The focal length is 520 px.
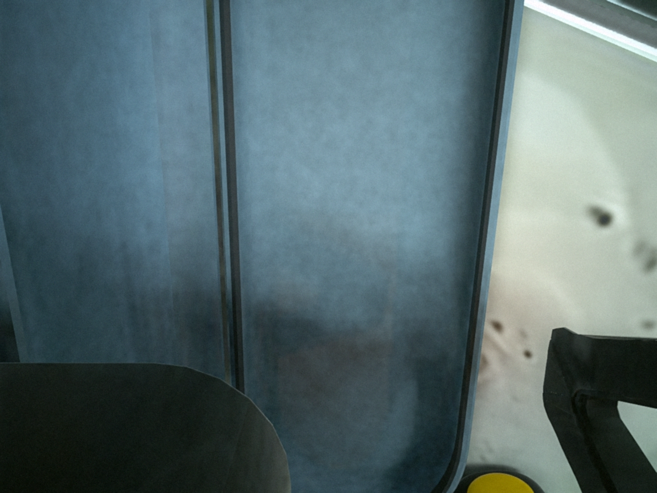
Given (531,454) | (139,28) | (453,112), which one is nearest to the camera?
(139,28)

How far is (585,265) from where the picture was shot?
12.8cm

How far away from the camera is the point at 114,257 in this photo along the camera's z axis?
4.04 inches

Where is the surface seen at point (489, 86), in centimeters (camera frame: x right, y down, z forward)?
(3.5, -3.5, 11.3)

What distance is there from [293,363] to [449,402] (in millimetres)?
43

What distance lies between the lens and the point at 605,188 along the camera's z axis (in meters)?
0.122

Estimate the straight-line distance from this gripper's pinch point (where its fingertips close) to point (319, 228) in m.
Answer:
0.041

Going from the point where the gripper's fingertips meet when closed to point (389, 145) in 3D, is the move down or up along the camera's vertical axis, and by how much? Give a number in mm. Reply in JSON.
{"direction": "up", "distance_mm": 47}

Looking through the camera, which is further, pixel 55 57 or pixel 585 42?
pixel 585 42

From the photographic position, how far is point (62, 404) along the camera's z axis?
2.0 centimetres

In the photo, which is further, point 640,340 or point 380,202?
point 380,202

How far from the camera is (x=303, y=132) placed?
125 mm

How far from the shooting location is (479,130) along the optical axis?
4.62 inches

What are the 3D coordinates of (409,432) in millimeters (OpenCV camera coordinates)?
(23, 52, 147)

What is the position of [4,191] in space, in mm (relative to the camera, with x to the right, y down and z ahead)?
(-46, -8, 75)

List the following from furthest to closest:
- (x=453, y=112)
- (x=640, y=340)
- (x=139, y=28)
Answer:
(x=453, y=112), (x=139, y=28), (x=640, y=340)

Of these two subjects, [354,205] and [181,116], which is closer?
[181,116]

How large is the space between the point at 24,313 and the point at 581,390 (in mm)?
90

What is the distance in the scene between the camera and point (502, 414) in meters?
0.144

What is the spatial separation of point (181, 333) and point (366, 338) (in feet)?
0.156

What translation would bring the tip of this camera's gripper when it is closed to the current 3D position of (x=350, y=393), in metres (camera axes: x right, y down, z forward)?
(0.009, 0.017, 0.044)

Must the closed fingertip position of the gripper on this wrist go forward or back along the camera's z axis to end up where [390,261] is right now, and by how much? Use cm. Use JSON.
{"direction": "forward", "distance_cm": 3.1}

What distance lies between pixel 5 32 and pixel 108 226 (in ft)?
0.123

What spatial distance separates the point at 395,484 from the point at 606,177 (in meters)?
0.100

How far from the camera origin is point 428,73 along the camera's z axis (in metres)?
0.117

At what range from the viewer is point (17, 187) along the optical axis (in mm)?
77
